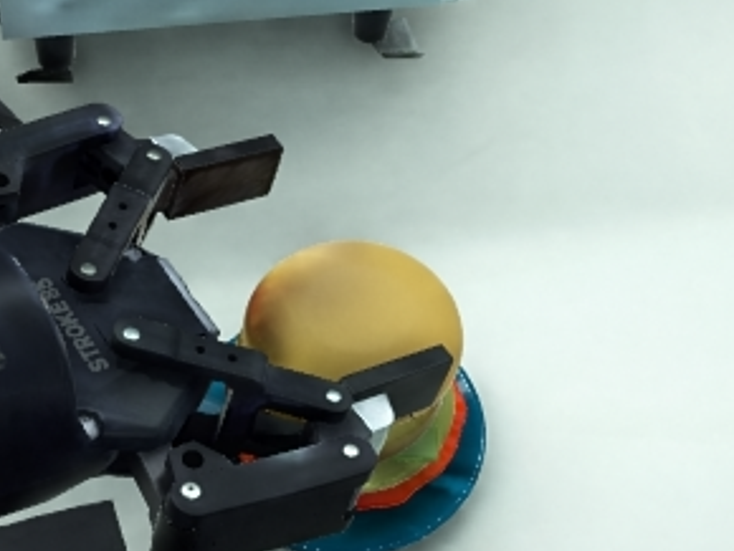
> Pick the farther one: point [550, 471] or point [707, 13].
Point [707, 13].
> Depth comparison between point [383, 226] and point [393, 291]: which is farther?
Point [383, 226].
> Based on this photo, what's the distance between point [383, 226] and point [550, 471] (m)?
0.116 meters.
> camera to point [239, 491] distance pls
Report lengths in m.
0.501 meters.
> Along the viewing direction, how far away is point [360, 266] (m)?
0.606 meters.
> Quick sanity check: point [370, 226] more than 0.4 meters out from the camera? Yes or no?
Yes.
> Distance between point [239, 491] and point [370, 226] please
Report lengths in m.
0.224 meters.
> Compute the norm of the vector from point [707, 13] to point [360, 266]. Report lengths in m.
0.256 meters.
